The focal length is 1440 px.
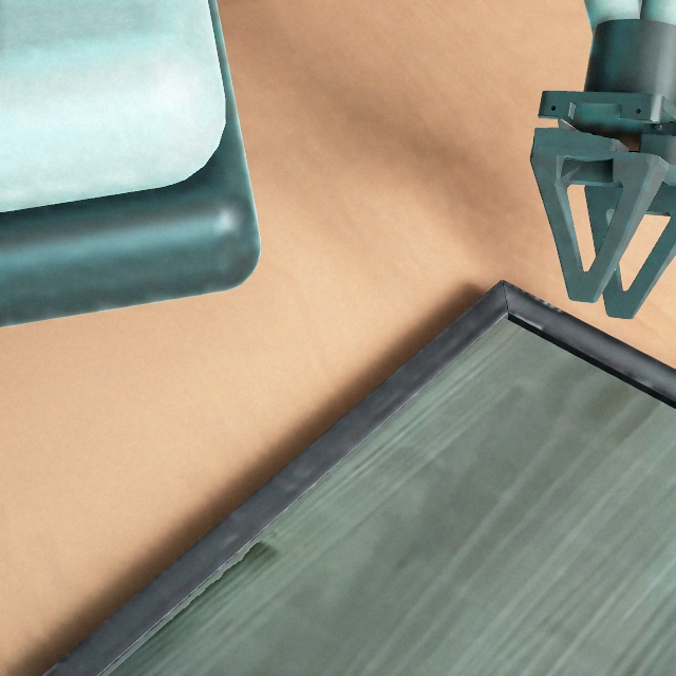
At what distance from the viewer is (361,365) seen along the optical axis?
0.803 meters

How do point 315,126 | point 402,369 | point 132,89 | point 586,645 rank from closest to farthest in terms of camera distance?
point 586,645
point 132,89
point 402,369
point 315,126

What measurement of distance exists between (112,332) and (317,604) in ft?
0.796

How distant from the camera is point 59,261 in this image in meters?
0.748

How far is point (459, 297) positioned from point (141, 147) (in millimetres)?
220

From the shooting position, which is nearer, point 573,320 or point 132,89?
point 132,89

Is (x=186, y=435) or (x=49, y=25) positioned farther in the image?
(x=186, y=435)

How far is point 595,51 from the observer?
0.746 metres

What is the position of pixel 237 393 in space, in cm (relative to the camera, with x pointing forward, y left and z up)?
(79.5, 5.6, -3.1)

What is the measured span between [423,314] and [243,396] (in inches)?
4.61

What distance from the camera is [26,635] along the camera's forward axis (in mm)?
690

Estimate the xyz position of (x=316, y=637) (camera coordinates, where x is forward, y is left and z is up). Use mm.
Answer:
(658, 10, -137)

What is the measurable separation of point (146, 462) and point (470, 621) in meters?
0.204

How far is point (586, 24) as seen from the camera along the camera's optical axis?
3.379 ft

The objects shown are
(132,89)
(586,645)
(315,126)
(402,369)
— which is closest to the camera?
(586,645)

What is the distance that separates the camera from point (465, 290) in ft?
2.756

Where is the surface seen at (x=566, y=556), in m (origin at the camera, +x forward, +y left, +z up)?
(0.680, -0.108, -0.103)

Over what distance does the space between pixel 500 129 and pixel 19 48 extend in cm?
35.7

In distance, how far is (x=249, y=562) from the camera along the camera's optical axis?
2.268 ft

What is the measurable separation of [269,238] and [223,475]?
0.626 feet

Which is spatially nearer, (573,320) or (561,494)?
(561,494)

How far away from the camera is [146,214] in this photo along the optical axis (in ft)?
2.458

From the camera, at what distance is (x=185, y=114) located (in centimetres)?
71.3
